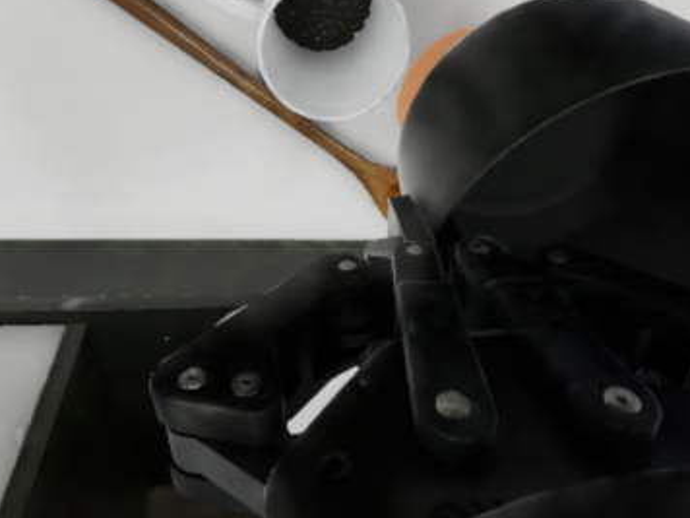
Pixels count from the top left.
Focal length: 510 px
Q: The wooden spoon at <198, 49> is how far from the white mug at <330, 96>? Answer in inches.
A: Estimated: 3.5 inches.
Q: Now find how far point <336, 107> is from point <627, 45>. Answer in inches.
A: 6.2 inches or so.
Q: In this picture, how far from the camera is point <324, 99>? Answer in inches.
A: I'd say 10.5 inches.
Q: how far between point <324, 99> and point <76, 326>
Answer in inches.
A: Best guess: 8.9 inches.
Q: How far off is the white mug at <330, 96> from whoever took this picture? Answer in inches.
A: Close to 10.6 inches.
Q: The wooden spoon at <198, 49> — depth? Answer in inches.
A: The wooden spoon at <198, 49> sits about 11.5 inches away.
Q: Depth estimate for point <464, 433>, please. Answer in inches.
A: 2.9 inches, roughly.
